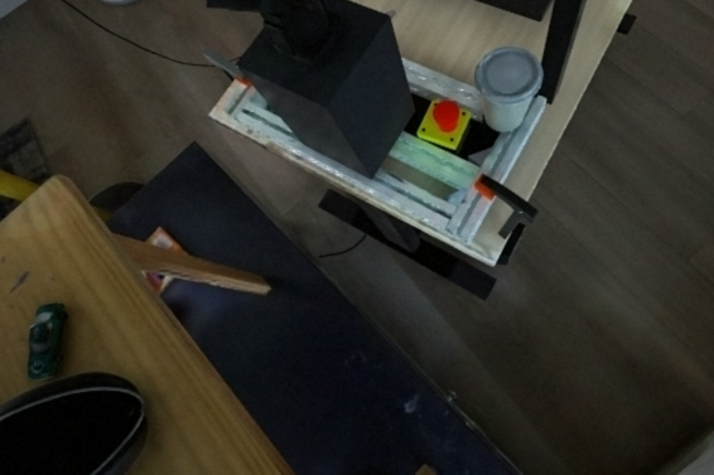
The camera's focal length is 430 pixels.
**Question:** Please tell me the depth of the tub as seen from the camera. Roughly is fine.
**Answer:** About 0.57m

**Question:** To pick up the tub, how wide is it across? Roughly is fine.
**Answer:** About 0.09m

